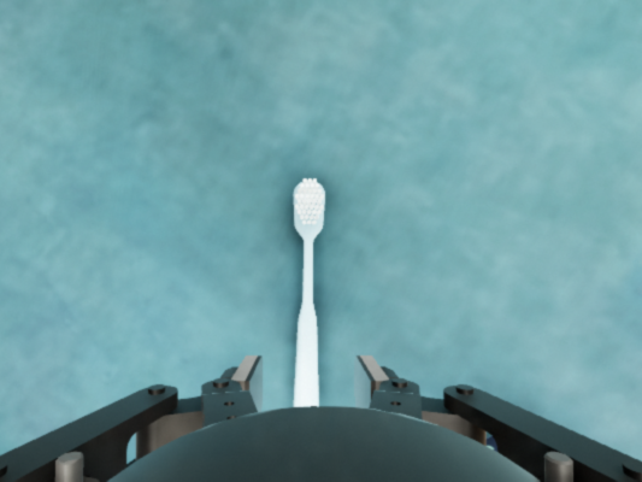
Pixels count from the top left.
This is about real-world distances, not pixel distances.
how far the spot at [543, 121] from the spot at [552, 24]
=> around 56 mm
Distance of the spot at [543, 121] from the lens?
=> around 235 mm
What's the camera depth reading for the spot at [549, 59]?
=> around 237 mm
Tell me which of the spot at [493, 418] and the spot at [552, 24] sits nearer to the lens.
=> the spot at [493, 418]
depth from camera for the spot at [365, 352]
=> around 226 mm
